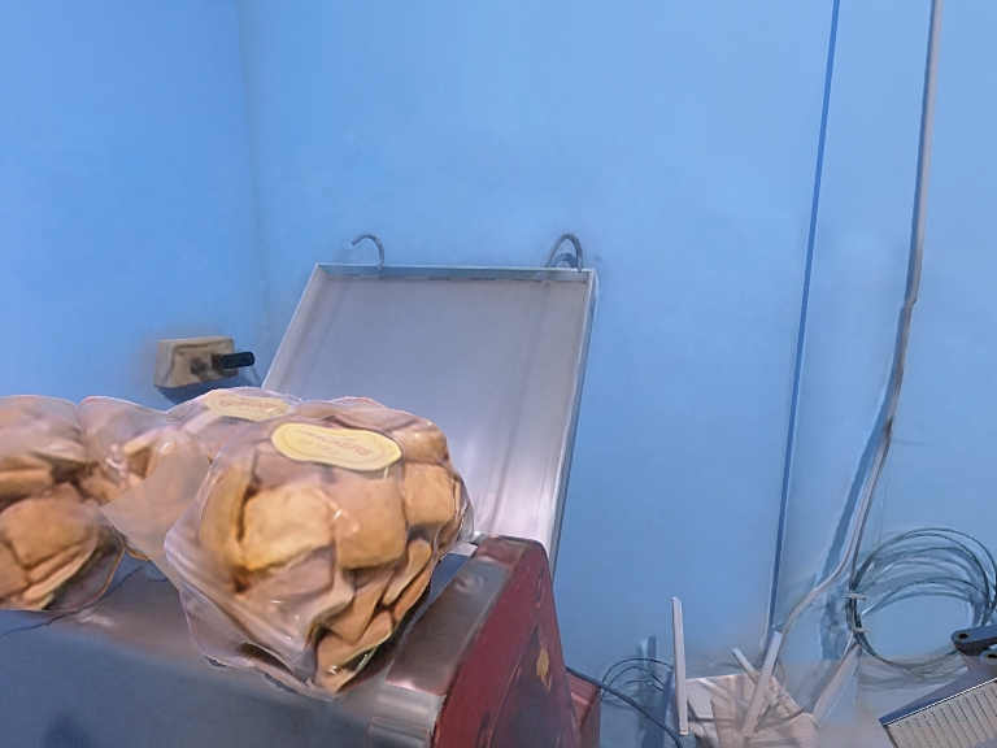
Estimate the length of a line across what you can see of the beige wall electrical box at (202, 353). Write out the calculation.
Physical size ≈ 7.4 cm
Opposite edges: (201, 337), (205, 381)
Size in pixels = √((205 − 201)² + (381 − 337)²) = 44 px
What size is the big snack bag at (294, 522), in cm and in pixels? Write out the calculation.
Physical size ≈ 12.1 cm
Opposite edges: (210, 469), (424, 605)
Size in pixels = √((424 − 210)² + (605 − 469)²) = 254 px
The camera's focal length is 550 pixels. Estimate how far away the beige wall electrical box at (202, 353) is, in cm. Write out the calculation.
Depth = focal length × physical size ÷ size in pixels = 550 × 7.4 ÷ 44 = 92.5 cm
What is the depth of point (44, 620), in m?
0.303
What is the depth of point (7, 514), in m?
0.276
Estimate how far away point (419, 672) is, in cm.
24.6
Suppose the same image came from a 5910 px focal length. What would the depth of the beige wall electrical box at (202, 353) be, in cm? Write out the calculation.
Depth = focal length × physical size ÷ size in pixels = 5910 × 7.4 ÷ 44 = 994.0 cm
